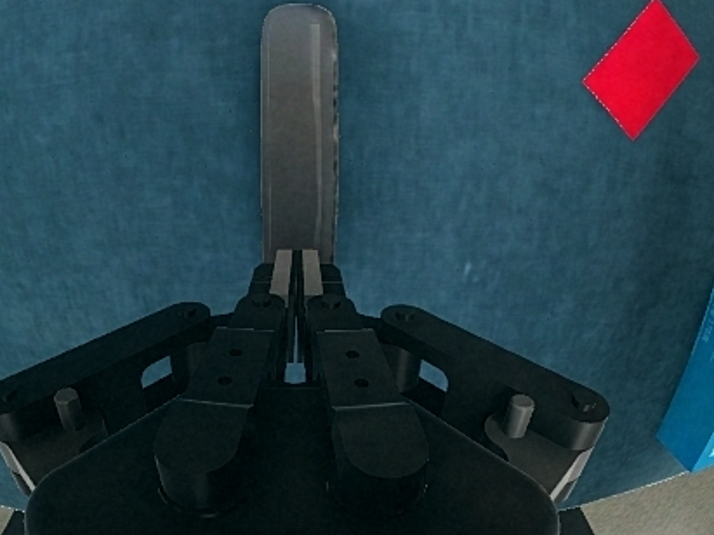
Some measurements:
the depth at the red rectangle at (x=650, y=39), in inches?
7.3 inches from the camera.
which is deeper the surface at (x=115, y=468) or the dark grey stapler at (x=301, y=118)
Farther: the dark grey stapler at (x=301, y=118)
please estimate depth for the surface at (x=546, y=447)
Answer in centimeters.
Looks like 8.0 centimeters.
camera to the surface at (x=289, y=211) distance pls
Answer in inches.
I'd estimate 6.3 inches.
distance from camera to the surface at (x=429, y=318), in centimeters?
The camera is 11.1 centimeters from the surface at (x=429, y=318).
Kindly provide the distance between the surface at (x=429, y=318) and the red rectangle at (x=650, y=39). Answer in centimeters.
Roughly 20.2 centimeters in a straight line.
